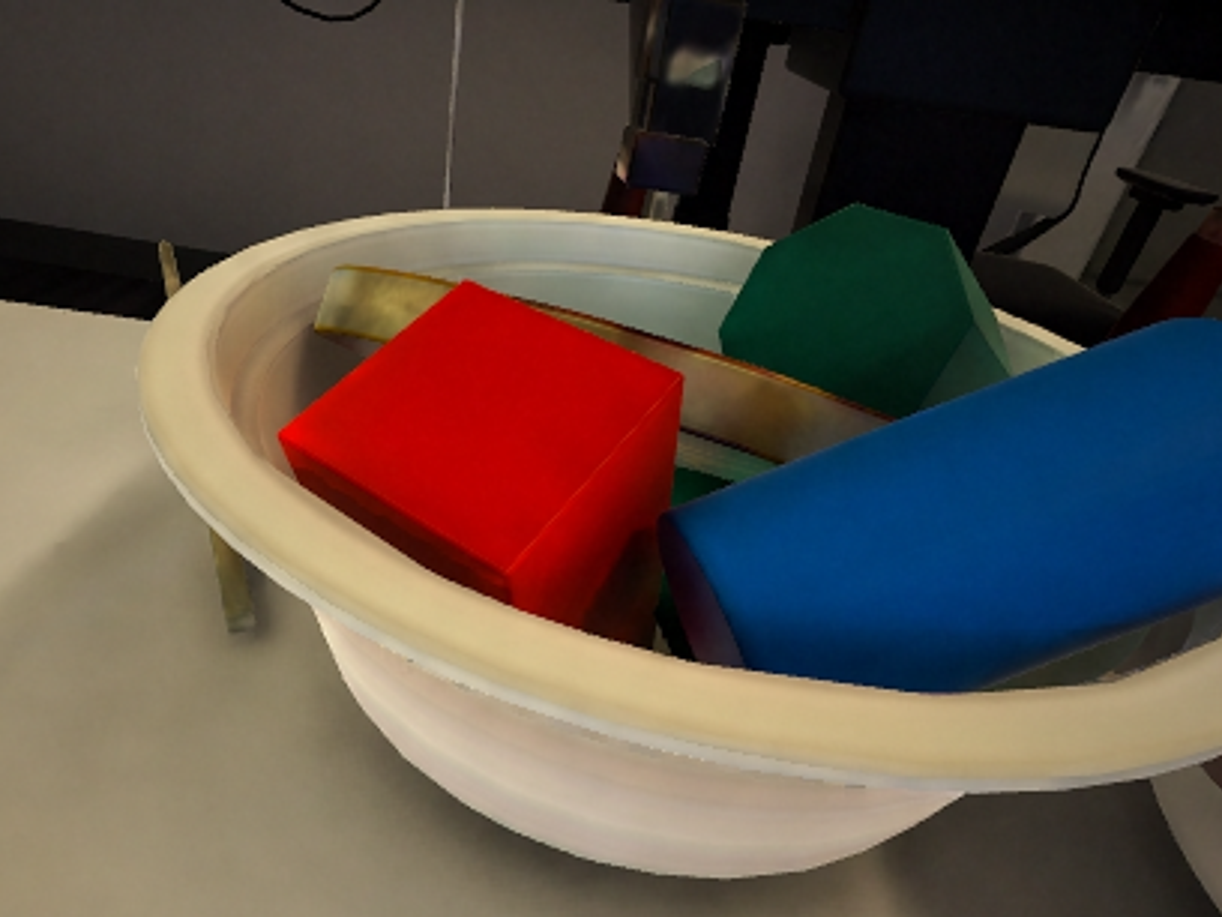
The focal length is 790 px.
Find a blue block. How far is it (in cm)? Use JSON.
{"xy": [1046, 510], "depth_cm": 7.2}
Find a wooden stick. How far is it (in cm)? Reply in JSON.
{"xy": [232, 594], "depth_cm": 14.2}
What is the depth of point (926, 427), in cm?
8.0
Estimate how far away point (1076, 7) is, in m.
0.265
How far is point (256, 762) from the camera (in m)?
0.120
